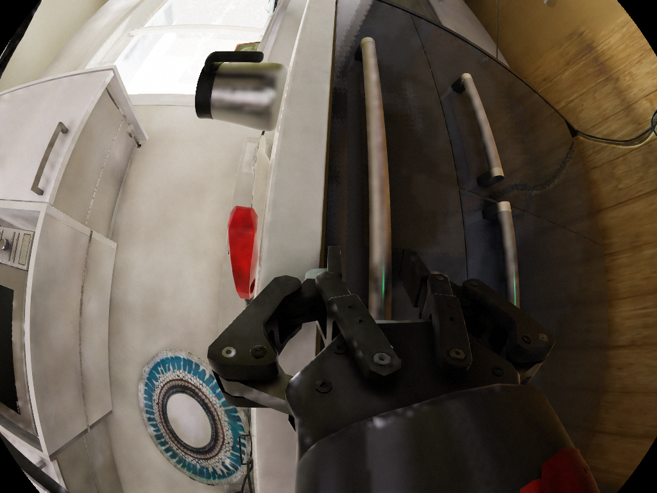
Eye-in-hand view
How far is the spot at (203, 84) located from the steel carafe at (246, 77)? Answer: 84 millimetres
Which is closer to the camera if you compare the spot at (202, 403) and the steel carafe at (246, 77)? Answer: the steel carafe at (246, 77)
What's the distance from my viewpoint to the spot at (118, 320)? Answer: 623 millimetres
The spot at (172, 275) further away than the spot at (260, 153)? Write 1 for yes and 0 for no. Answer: 1
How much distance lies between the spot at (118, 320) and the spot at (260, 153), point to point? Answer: 743 millimetres
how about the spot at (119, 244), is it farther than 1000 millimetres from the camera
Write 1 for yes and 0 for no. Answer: 0
